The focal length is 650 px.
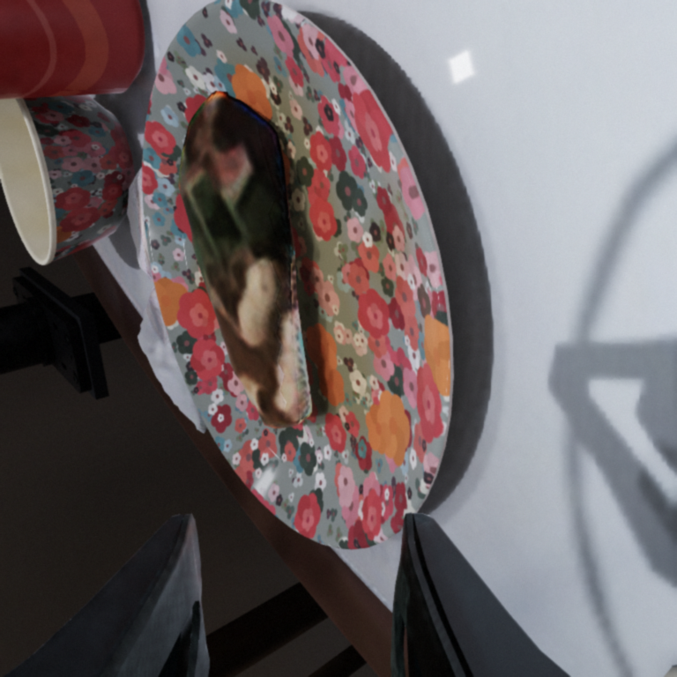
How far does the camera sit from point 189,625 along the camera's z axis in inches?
3.75

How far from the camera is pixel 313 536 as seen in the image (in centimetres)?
27.6

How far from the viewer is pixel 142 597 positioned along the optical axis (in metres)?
0.07

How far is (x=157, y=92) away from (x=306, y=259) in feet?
0.34

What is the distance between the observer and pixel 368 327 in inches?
9.23

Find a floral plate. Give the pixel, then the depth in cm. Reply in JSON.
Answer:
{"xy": [363, 367], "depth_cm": 24.4}

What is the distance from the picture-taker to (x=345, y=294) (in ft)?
0.79

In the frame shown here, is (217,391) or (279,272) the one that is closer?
(279,272)

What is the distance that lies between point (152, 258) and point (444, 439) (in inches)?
8.22

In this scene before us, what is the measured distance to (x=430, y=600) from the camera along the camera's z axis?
73 millimetres

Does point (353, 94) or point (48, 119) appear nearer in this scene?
point (353, 94)

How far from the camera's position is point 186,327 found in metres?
0.34

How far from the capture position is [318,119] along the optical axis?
221 millimetres

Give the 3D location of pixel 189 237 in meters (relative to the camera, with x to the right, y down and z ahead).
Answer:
(-0.074, -0.050, 0.325)

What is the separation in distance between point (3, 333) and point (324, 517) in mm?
456

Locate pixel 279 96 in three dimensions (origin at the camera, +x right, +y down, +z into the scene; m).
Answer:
(-0.021, -0.087, 0.235)

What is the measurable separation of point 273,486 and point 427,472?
12.1 cm

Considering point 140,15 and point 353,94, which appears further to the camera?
point 140,15
